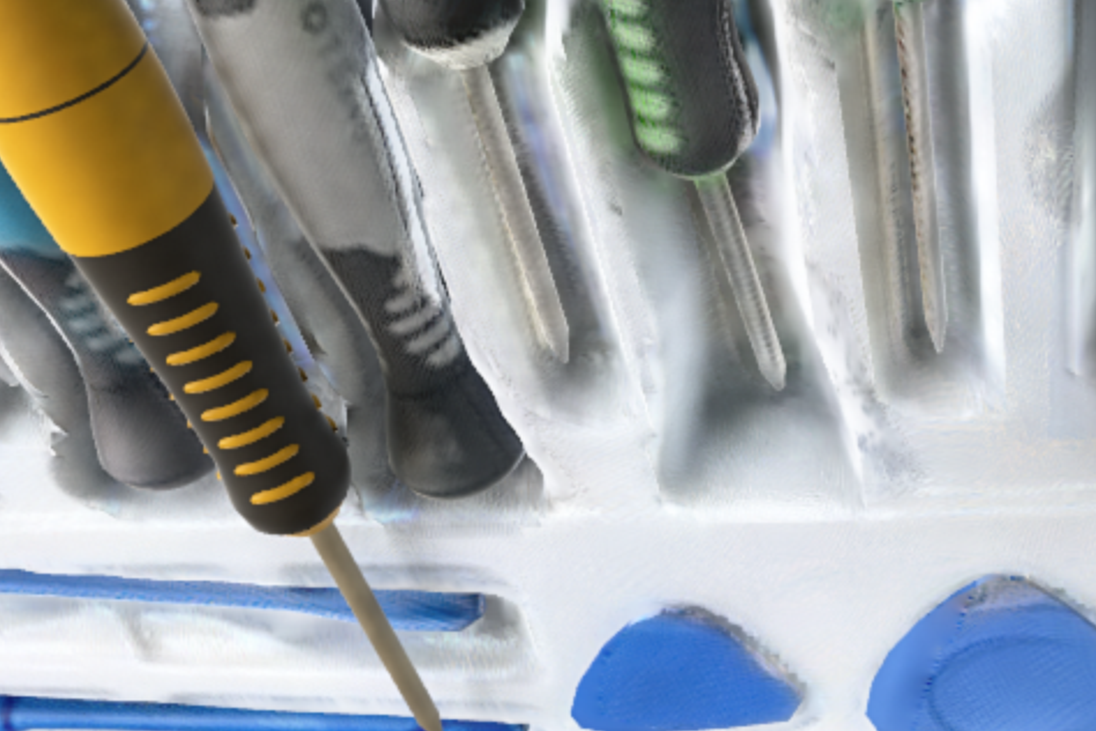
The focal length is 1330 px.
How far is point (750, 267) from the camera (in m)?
0.133
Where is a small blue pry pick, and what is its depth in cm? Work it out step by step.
Pixel: (678, 676)
Edges: (587, 670), (776, 670)
Size in pixels = 776 − 587 = 189 px
True size ≈ 2.3 cm
Depth = focal length × true size ÷ size in pixels = 1330 × 2.3 ÷ 189 = 16.2 cm
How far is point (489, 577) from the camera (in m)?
0.154
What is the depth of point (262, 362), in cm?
12.6
